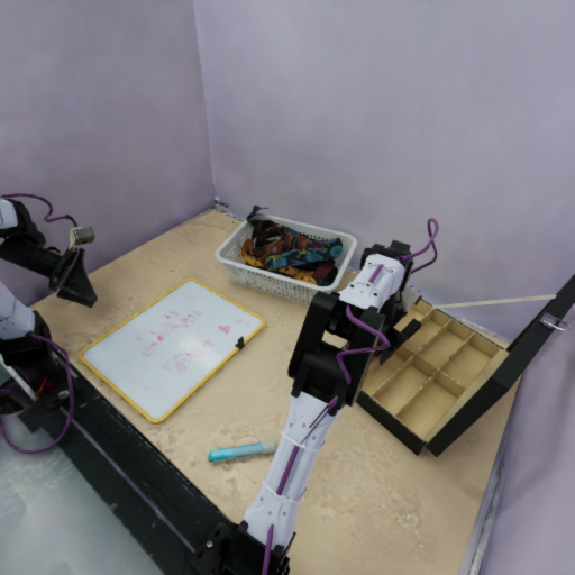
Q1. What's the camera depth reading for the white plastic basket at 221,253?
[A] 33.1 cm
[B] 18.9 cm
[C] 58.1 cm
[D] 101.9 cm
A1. [D] 101.9 cm

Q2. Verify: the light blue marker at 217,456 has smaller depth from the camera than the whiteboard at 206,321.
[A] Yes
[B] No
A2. [A] Yes

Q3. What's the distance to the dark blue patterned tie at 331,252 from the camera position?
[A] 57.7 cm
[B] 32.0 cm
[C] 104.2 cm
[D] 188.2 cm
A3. [C] 104.2 cm

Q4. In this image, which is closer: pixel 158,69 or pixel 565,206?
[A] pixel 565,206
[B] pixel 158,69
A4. [A] pixel 565,206

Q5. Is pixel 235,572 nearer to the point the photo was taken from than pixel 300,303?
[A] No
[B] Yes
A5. [B] Yes

